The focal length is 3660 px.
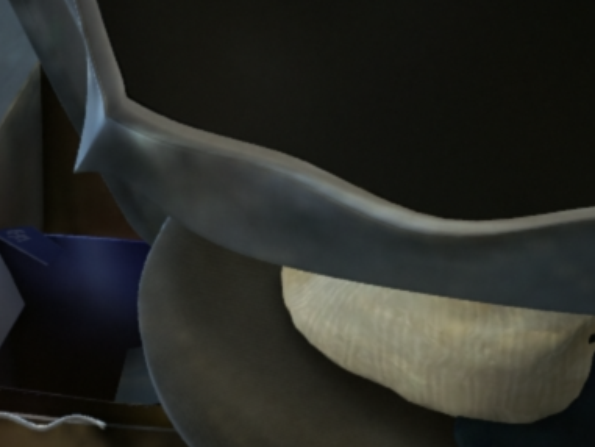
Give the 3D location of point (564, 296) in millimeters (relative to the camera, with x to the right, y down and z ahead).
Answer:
(118, 32, 1619)

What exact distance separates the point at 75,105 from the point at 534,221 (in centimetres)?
34.7

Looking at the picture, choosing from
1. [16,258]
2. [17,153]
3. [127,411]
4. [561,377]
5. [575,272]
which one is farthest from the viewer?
[17,153]

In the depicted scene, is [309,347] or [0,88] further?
[0,88]

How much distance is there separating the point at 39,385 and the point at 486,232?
1.30 metres

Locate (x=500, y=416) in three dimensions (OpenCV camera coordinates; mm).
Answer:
(98, 93, 1765)

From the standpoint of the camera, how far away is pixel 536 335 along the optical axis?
173.4 cm

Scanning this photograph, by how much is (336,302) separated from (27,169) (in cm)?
125.5

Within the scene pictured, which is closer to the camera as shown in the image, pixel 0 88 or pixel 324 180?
pixel 324 180

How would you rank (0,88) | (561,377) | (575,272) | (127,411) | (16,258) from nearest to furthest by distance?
(575,272)
(561,377)
(127,411)
(16,258)
(0,88)

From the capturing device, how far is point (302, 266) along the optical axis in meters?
1.67

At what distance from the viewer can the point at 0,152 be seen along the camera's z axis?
9.720 feet

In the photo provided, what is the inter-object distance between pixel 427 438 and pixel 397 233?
0.19 meters

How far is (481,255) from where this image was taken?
1.62 meters

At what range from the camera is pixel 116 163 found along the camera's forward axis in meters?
1.74

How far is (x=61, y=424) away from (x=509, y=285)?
1050mm

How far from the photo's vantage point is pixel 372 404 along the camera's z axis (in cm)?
180.9

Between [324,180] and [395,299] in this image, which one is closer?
[324,180]

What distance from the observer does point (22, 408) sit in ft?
8.75

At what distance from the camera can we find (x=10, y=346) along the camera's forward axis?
2.86 metres

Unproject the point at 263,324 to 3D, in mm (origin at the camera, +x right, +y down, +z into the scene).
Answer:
(-17, 51, 1853)

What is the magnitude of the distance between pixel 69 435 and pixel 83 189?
1.605ft

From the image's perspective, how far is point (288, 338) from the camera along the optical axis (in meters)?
1.85
